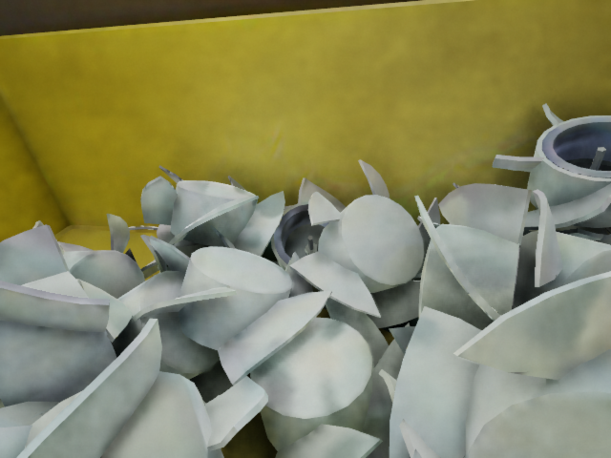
How far into the scene is the white impeller @ (377, 241), counting from the camera (cm)?

8.1 centimeters

How far into the scene is point (293, 187), counting from the camera (cm)?

12.7 centimeters

How far into the scene is point (378, 354), counting from the camera (cm)?

7.9 centimeters

